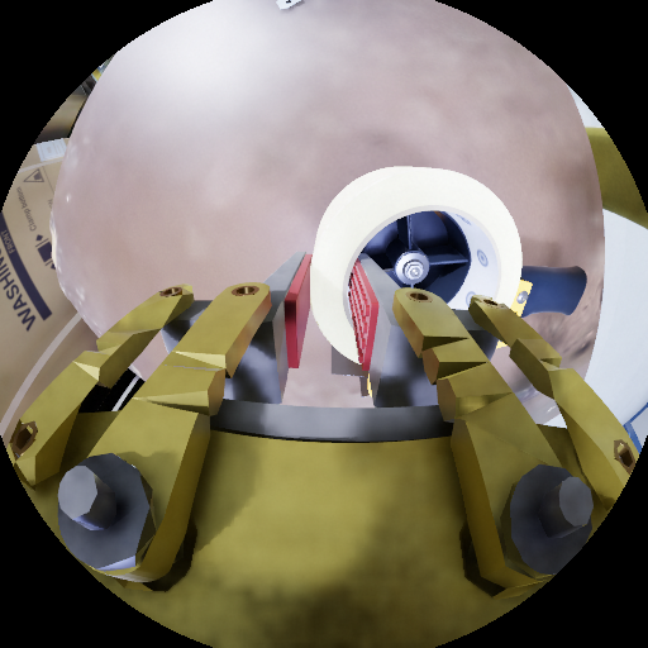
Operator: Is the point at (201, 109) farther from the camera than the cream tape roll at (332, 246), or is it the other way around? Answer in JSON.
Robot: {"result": "point at (201, 109)"}
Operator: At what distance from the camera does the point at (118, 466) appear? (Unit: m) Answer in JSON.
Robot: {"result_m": 0.011}
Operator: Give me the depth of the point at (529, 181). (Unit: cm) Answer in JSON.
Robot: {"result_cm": 12.2}
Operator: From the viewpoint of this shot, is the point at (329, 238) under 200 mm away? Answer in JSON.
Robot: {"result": true}
